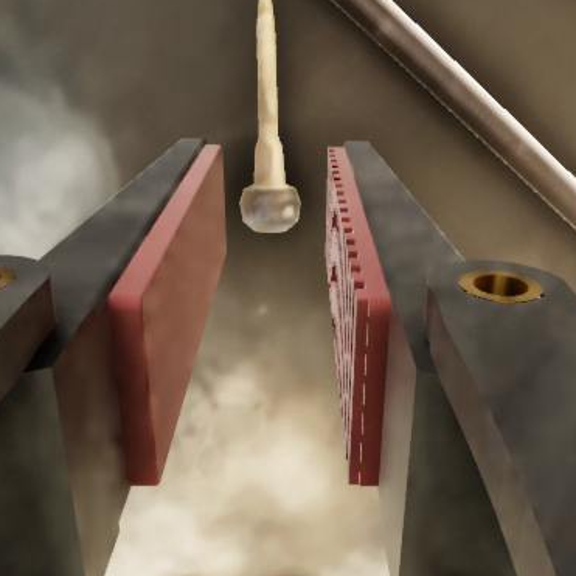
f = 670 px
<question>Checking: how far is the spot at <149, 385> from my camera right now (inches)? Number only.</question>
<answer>2.5</answer>
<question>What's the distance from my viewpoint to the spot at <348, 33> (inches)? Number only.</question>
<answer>5.5</answer>
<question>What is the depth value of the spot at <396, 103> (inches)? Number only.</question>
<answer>5.7</answer>
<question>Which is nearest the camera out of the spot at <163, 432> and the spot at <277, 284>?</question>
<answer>spot at <163, 432></answer>
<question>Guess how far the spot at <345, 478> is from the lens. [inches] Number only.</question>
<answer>7.3</answer>
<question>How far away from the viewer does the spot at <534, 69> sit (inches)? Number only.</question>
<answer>5.5</answer>
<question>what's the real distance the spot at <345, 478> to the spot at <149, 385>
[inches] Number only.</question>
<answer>5.2</answer>
